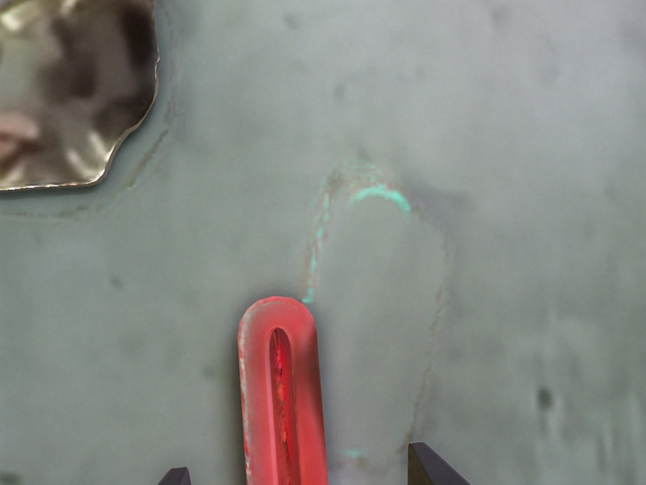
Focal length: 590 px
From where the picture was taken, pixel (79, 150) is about 0.141 meters away.
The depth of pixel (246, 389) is 0.124 meters.
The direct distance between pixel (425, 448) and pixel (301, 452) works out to 0.032 meters.
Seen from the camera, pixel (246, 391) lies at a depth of 0.124 meters.
